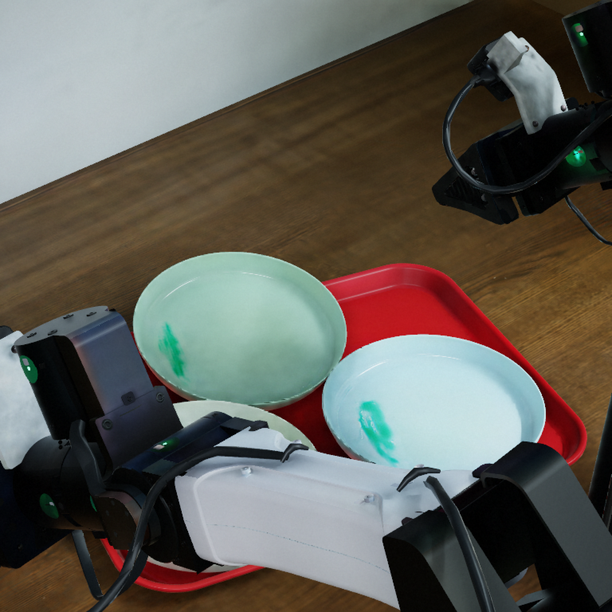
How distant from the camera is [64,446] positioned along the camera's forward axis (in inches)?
38.15

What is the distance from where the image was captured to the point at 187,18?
1.693 meters

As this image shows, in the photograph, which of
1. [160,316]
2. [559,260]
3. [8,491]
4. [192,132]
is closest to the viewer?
[8,491]

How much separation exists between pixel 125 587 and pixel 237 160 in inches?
31.53

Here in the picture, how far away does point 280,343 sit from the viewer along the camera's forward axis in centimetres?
144.2

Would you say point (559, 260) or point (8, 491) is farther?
point (559, 260)

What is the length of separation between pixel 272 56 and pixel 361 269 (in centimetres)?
35.6

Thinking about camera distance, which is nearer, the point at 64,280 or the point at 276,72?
the point at 64,280

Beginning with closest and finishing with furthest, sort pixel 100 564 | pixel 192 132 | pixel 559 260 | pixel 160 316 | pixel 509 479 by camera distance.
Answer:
pixel 509 479 < pixel 100 564 < pixel 160 316 < pixel 559 260 < pixel 192 132

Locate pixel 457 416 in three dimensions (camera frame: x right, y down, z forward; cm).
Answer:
(12.6, 9.2, 138.4)

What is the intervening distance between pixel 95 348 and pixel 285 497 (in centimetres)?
17.2

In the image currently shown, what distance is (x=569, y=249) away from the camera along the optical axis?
1597mm

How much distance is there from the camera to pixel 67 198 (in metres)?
1.641

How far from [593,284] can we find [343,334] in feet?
0.875

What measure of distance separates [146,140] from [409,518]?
1.075 metres

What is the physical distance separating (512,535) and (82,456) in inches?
10.43

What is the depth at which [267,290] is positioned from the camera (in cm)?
148.8

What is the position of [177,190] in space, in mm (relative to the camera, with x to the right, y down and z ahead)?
(-128, -115, 1659)

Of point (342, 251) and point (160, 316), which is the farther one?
point (342, 251)

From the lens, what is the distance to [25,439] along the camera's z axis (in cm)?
100.2

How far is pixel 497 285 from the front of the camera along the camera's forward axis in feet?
5.073

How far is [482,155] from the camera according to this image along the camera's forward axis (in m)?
1.249

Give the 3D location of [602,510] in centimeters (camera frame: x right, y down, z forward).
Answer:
(18.2, 12.5, 101.9)
